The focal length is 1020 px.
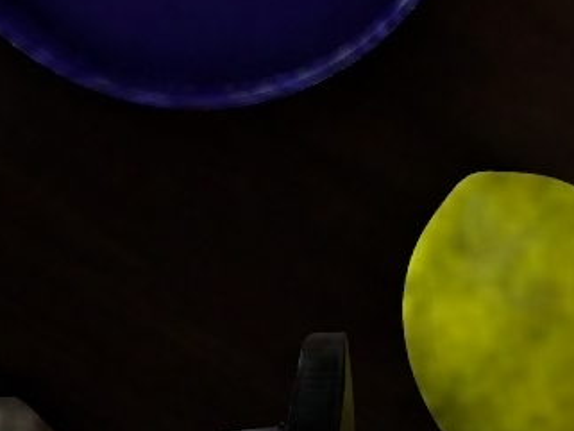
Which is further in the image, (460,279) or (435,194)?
(435,194)

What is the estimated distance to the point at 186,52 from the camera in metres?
0.183

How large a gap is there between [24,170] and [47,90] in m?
0.016

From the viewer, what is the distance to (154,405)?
0.680 feet

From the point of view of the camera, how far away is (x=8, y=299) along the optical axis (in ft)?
0.663

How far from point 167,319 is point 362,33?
68 mm

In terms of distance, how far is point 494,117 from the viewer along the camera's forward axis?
0.607 ft

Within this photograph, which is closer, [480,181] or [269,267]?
[480,181]

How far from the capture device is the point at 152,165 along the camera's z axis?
0.630 ft

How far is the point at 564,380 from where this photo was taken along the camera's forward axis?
0.150 metres

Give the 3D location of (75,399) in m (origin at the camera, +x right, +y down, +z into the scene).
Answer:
(-0.042, 0.037, 0.208)

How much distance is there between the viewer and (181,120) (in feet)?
0.621

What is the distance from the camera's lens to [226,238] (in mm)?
195

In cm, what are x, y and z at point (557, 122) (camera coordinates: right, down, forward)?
(5.0, -1.7, 18.4)

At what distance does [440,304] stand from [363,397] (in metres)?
0.052

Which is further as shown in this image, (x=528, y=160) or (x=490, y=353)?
(x=528, y=160)

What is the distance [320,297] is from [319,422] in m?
0.069

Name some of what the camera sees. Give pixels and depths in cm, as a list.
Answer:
- yellow toy lemon (492, 329): 15.2 cm
